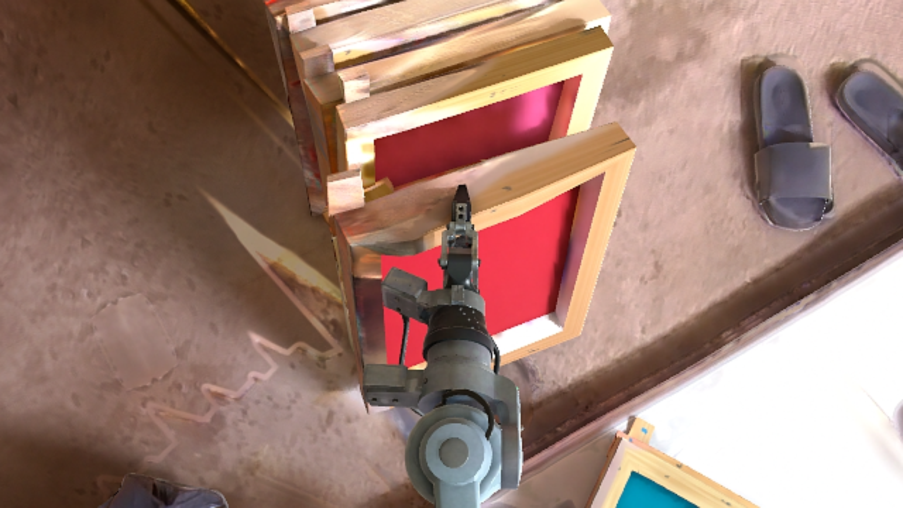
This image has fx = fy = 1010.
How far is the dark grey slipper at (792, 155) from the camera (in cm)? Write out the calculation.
Physical size ≈ 27.8 cm
Edge pixels: (790, 66), (794, 231)
Apparent size = √((794 - 790)² + (231 - 66)²) = 165 px
Distance from the camera = focal length · physical size / apparent size = 1010 · 27.8 / 165 = 170.2 cm
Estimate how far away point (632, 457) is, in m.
1.351
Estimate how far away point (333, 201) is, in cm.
104.7
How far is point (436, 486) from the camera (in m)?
0.882
